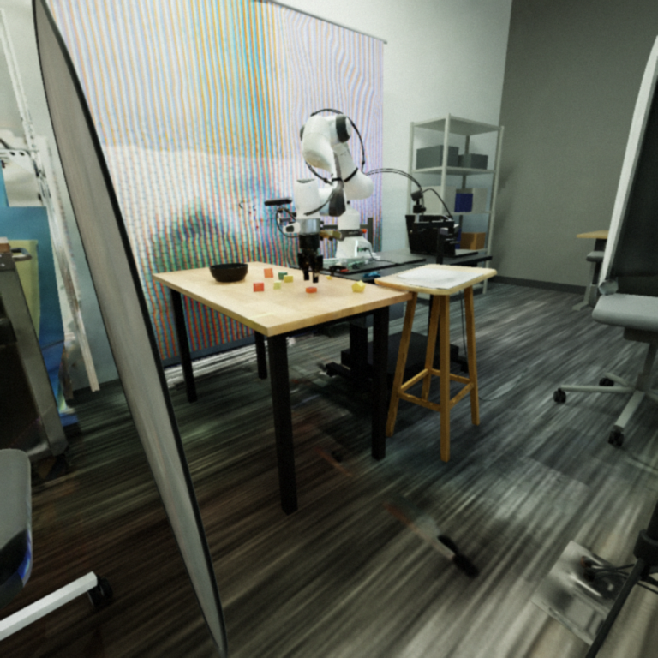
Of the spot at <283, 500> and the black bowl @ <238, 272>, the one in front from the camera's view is the spot at <283, 500>.
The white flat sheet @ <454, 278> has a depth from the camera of 1.4 m.
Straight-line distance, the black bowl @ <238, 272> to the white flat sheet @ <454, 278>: 0.9 m.
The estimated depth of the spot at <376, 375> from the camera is 1.4 m.
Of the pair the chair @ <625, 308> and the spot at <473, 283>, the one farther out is the chair @ <625, 308>.
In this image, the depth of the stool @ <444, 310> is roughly 1.4 m.
